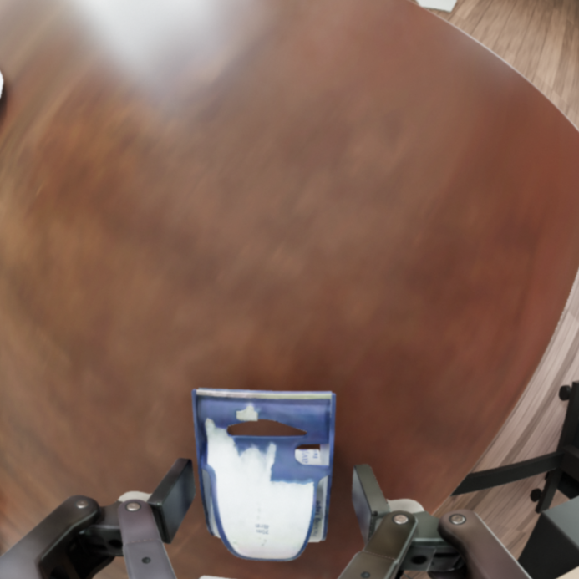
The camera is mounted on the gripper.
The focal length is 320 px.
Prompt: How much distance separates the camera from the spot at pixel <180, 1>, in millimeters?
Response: ~159 mm

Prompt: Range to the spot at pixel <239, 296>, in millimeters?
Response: ~160 mm

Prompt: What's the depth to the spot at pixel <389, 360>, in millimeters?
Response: ~159 mm

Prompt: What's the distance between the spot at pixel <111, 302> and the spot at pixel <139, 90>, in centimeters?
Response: ~13.6 cm

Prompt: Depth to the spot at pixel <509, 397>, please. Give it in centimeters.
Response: ~15.7 cm

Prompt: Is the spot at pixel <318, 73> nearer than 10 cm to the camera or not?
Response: no

